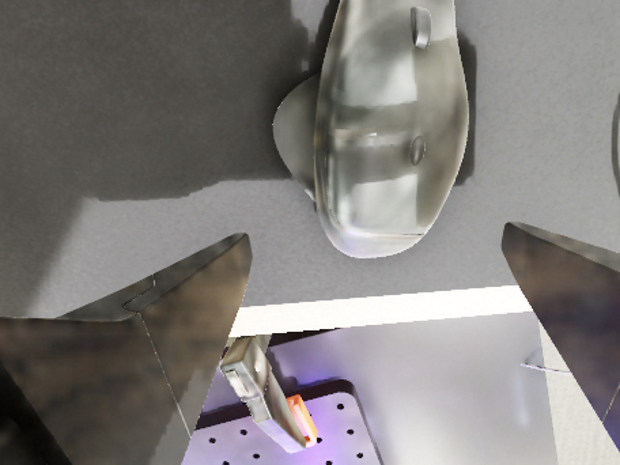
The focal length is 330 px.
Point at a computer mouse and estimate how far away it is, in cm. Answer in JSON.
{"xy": [362, 154], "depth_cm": 11.4}
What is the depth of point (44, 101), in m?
0.15
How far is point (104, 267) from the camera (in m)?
0.18
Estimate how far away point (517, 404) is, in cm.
25.9
